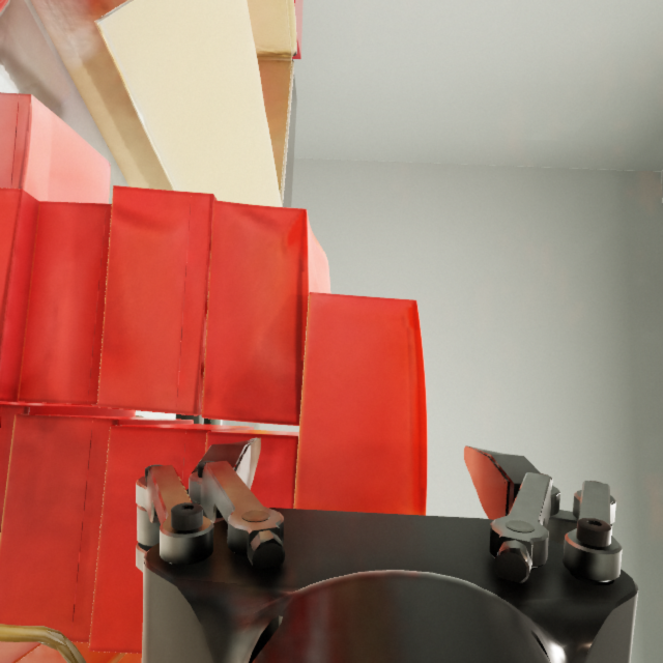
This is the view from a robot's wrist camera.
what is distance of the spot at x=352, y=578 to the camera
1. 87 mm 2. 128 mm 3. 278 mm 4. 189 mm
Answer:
1.
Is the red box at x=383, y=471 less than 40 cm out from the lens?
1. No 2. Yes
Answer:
2.
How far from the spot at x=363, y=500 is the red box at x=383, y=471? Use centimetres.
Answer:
1.3 cm
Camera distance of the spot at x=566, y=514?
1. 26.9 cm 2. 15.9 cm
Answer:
2.
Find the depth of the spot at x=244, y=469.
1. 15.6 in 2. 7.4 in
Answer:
2.
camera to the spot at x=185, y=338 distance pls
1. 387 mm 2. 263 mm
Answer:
2.
